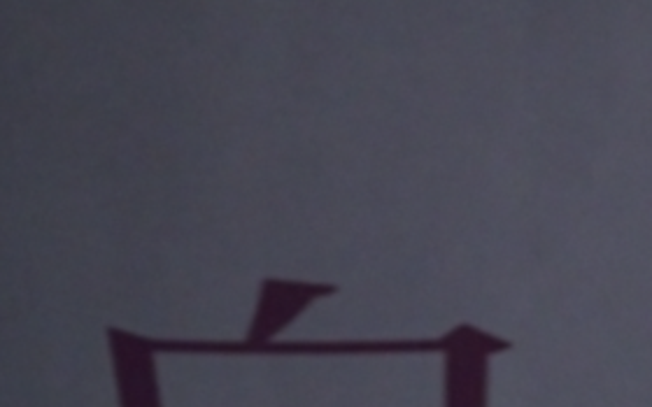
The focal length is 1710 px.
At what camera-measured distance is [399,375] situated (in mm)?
44

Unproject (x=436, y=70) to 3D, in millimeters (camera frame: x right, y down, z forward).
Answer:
(2, -3, 38)

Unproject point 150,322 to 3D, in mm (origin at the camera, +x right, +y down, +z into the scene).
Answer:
(-4, 3, 43)

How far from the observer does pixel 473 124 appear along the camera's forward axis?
3.9cm

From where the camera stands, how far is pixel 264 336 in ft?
0.141

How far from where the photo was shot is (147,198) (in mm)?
40

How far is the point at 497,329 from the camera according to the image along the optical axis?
4.3 centimetres

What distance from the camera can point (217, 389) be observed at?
0.146ft

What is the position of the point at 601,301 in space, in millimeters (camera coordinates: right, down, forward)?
(7, 2, 42)

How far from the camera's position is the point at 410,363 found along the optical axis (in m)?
0.043

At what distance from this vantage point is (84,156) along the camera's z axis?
4.0cm

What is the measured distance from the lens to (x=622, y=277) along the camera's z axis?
4.2 cm
